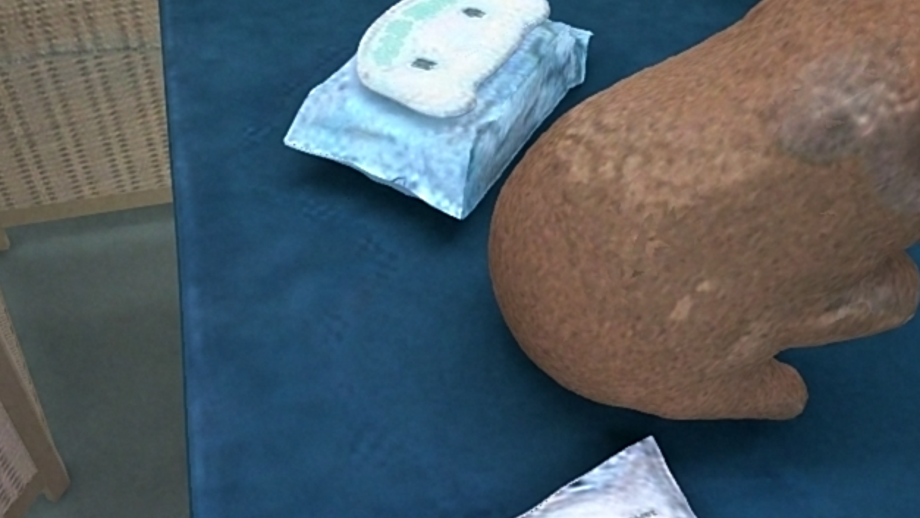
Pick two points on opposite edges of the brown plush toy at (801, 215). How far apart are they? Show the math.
Real span ≈ 12.4 cm
Edges: (669, 57), (895, 327)
Span in pixels = √((895 − 669)² + (327 − 57)²) = 352 px
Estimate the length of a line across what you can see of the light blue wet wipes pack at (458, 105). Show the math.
Real span ≈ 10.4 cm
Edges: (368, 28), (515, 154)
Span in pixels = √((515 − 368)² + (154 − 28)²) = 194 px
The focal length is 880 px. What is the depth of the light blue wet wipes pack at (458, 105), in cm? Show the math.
Distance from the camera = focal length × real span ÷ span in pixels = 880 × 10.4 ÷ 194 = 47.2 cm
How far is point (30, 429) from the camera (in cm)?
106.7
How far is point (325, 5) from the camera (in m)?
0.596
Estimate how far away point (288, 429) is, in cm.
36.9
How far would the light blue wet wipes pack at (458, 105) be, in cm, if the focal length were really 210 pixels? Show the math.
Distance from the camera = focal length × real span ÷ span in pixels = 210 × 10.4 ÷ 194 = 11.3 cm
